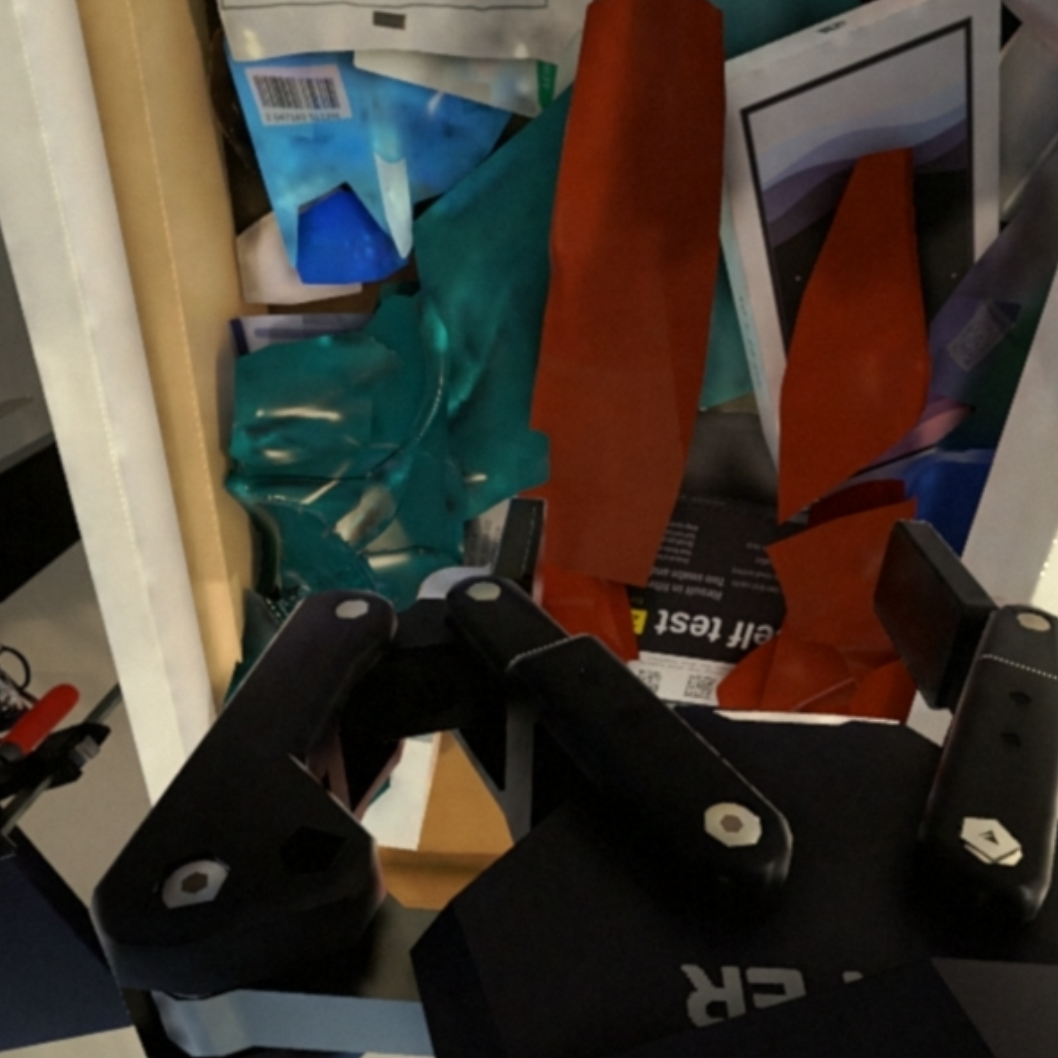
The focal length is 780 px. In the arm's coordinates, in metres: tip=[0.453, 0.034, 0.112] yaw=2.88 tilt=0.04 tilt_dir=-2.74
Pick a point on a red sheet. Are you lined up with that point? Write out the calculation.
Red sheet: at (631, 74)
Spot straight below the gripper: (654, 385)
Error right in the picture ~ -0.017 m
Error up in the picture ~ 0.095 m
Picture right, in the arm's axes = (cos(yaw), sin(yaw)) = (cos(2.88), sin(2.88)) = (-0.966, 0.259)
Picture up, in the arm's axes = (-sin(yaw), cos(yaw)) = (-0.259, -0.966)
Move = error right * picture right + error up * picture up = -0.017 * (-0.966, 0.259) + 0.095 * (-0.259, -0.966) = (-0.008, -0.096) m
Goal = tip + move = (0.453, 0.034) + (-0.008, -0.096) = (0.445, -0.062) m
Length of the move = sqrt((-0.008)**2 + (-0.096)**2) = 0.096 m
Lined up (within 0.02 m)? 0.096 >= 0.02, so no
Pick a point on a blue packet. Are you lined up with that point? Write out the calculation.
Blue packet: at (421, 144)
Spot straight below the gripper: (654, 385)
Error right in the picture ~ -0.089 m
Error up in the picture ~ 0.071 m
Picture right, in the arm's axes = (cos(yaw), sin(yaw)) = (cos(2.88), sin(2.88)) = (-0.966, 0.259)
Picture up, in the arm's axes = (-sin(yaw), cos(yaw)) = (-0.259, -0.966)
Move = error right * picture right + error up * picture up = -0.089 * (-0.966, 0.259) + 0.071 * (-0.259, -0.966) = (0.068, -0.092) m
Goal = tip + move = (0.453, 0.034) + (0.068, -0.092) = (0.521, -0.058) m
Length of the move = sqrt(0.068**2 + (-0.092)**2) = 0.114 m
Lined up (within 0.02 m)? 0.114 >= 0.02, so no
